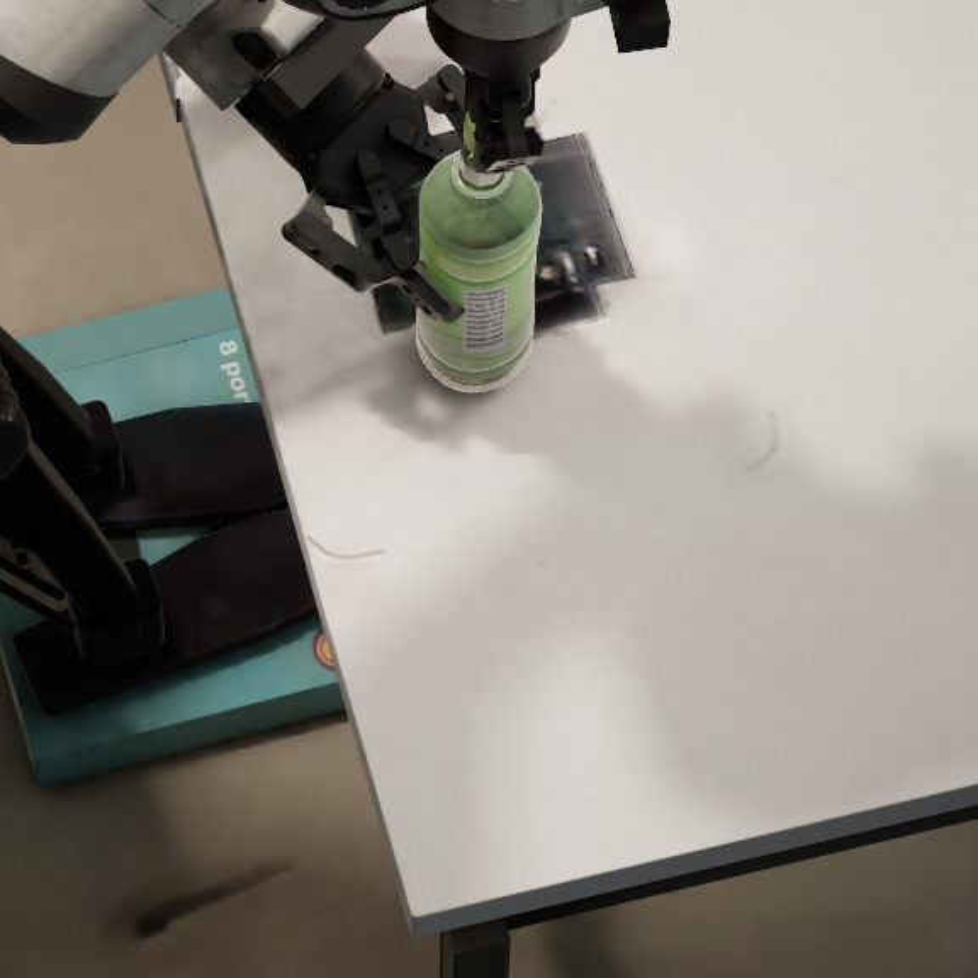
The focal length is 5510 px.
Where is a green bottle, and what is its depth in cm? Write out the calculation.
Location: (472, 214)
Endpoints: (426, 267), (534, 270)
Span in pixels = √((534 - 426)² + (270 - 267)²) = 108 px
Real span ≈ 6.0 cm
Distance from the camera = focal length · real span / span in pixels = 5510 · 6.0 / 108 = 306.1 cm
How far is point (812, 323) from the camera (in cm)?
314.3
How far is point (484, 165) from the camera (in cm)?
287.3
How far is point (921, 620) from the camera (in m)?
3.054
